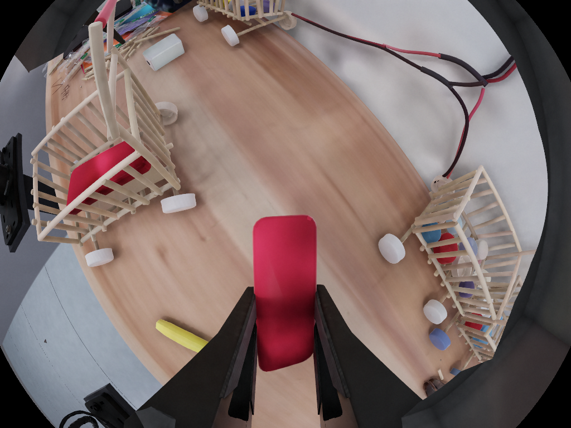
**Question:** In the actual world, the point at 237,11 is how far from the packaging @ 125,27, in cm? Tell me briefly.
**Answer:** I'd say 23.1 cm.

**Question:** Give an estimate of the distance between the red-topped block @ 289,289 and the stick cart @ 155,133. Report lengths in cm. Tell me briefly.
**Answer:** Around 15.2 cm.

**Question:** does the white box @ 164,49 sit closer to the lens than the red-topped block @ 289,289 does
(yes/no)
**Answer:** No.

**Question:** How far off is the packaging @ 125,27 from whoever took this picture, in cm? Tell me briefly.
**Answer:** About 19.5 cm.

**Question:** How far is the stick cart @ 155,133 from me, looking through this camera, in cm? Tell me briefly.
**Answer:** Around 14.3 cm.

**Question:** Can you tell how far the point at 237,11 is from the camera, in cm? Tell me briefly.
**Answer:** I'd estimate 16.9 cm.

